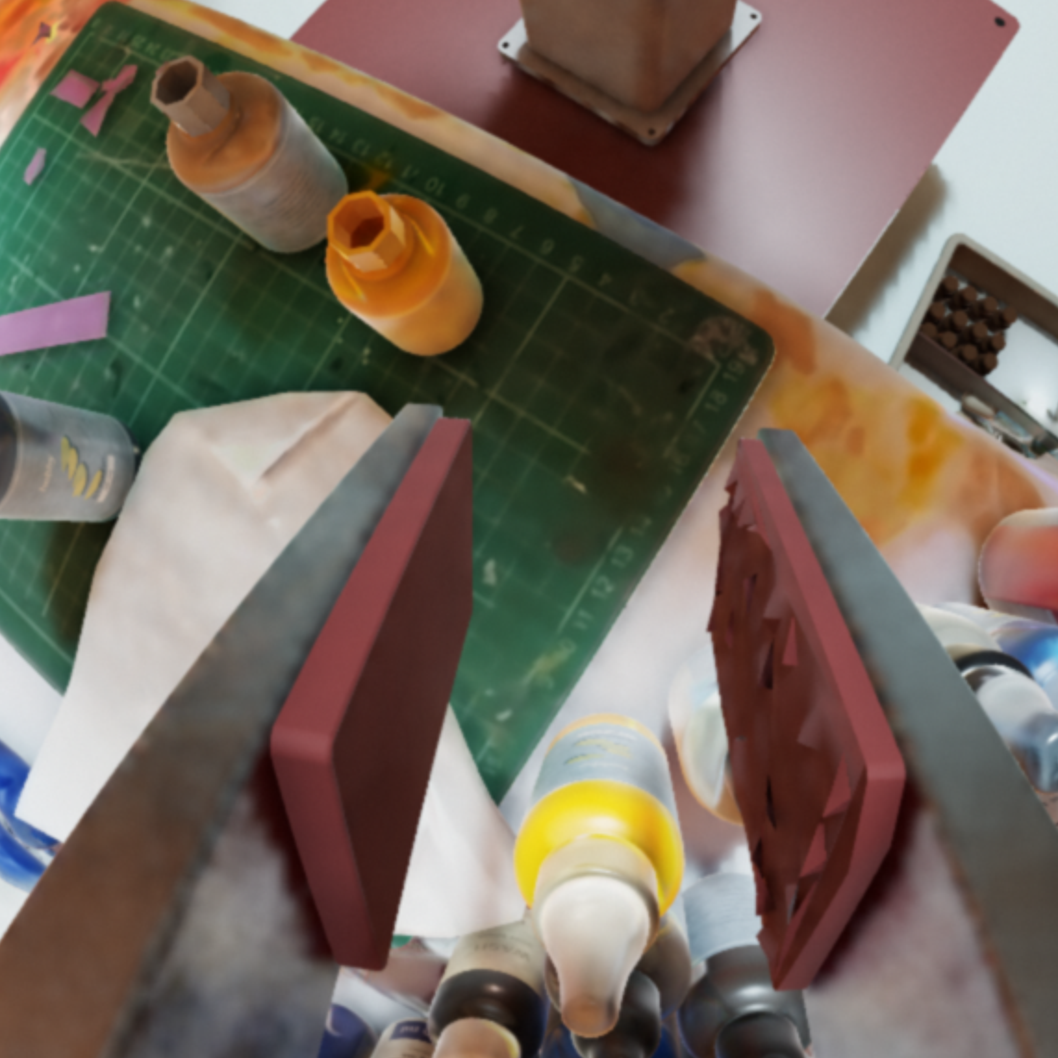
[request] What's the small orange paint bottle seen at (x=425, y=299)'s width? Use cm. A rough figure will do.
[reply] Approximately 3 centimetres.
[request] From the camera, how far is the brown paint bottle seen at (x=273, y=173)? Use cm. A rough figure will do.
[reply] Approximately 17 centimetres.
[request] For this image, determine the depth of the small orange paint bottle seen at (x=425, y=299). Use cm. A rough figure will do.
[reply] Approximately 17 centimetres.
